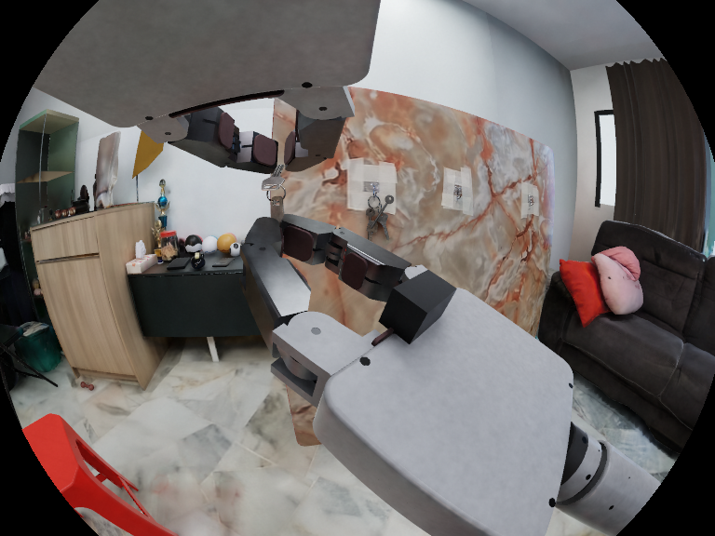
In camera coordinates, the greyish-beige ornament near 106,157 has a depth of eight hundred one millimetres.
The nearer to the camera, of the small cushion near 627,256 and the wooden cabinet door near 77,305, is the wooden cabinet door.
The depth of the red cushion near 591,292 is nine hundred fifty-six millimetres.
From the lens, the pink cushion near 619,282 is about eight hundred forty-seven millimetres away.
